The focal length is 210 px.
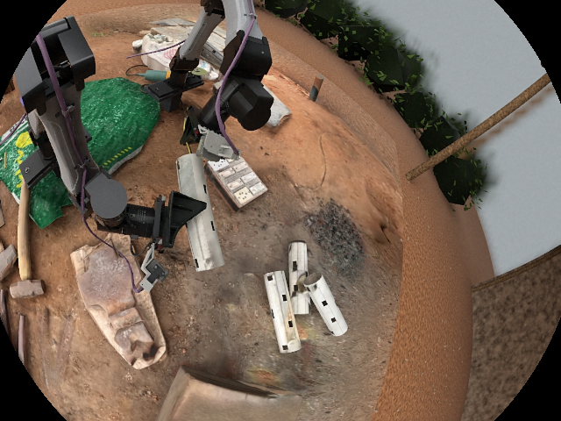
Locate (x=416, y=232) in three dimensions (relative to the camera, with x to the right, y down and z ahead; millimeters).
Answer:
(1093, 179, 1404)

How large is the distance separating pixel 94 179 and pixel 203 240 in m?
0.23

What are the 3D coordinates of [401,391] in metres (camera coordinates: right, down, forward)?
(0.629, 0.938, 0.642)

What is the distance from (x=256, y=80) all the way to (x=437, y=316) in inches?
73.49

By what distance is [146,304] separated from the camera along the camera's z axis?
0.38 metres

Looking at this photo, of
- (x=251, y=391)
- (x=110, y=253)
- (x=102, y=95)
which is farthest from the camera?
(x=102, y=95)

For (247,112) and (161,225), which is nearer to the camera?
(247,112)

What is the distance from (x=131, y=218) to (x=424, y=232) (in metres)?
2.00

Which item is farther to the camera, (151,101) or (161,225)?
(151,101)

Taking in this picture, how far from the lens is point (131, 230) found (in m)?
0.29

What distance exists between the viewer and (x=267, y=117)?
13.48 inches

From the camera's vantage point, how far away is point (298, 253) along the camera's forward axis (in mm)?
637

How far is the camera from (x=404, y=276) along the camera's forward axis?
40.25 inches

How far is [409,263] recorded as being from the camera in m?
1.13

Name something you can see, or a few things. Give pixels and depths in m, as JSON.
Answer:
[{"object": "pipe", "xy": [295, 270], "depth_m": 0.611}]

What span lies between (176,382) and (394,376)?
95.6cm

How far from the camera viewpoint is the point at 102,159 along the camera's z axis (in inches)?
17.49

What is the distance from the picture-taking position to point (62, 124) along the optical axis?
0.12 metres
